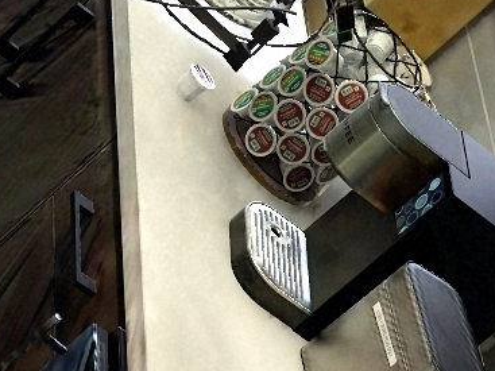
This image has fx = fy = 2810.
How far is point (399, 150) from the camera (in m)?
3.98
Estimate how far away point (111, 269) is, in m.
3.96
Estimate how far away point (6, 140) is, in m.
4.49
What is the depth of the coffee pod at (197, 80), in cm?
444.9
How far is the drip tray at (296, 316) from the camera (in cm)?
428.5
